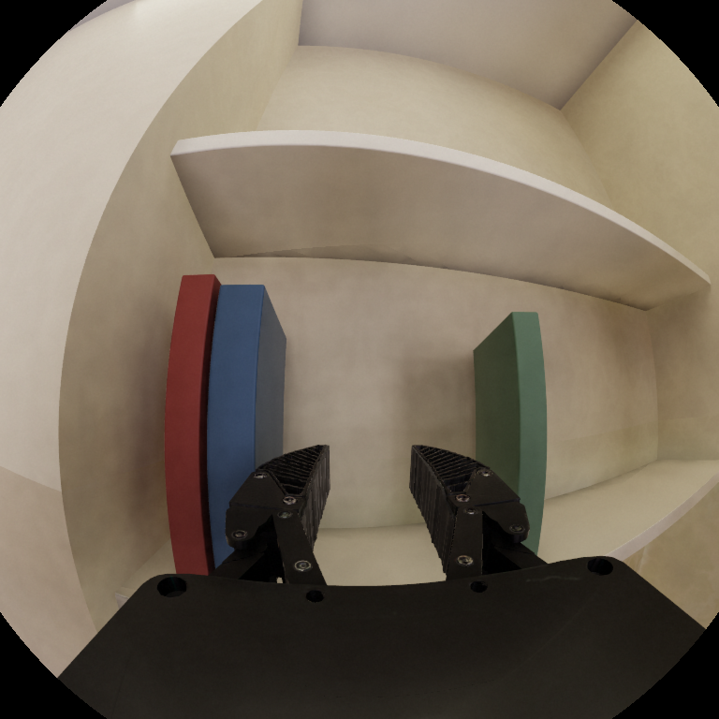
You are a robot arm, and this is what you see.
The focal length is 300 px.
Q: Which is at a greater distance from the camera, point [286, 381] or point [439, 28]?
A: Point [439, 28]
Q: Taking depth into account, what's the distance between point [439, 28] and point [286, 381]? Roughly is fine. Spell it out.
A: Ninety-eight centimetres
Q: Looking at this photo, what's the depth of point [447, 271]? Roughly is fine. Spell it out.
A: Forty-one centimetres
